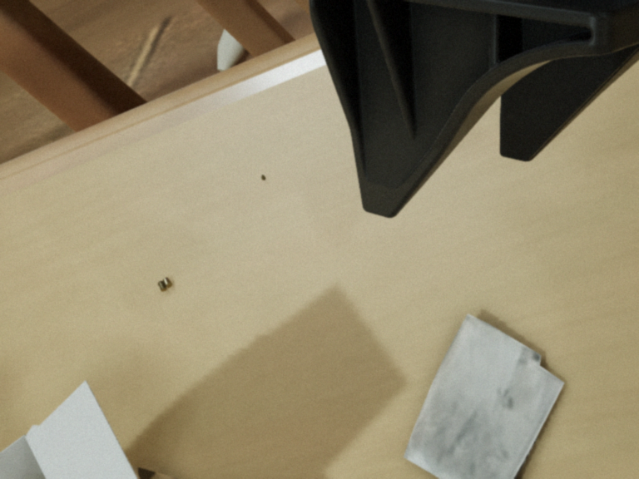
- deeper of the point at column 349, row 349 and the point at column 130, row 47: point at column 130, row 47
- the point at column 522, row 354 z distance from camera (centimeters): 57.7
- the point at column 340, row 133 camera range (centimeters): 66.2
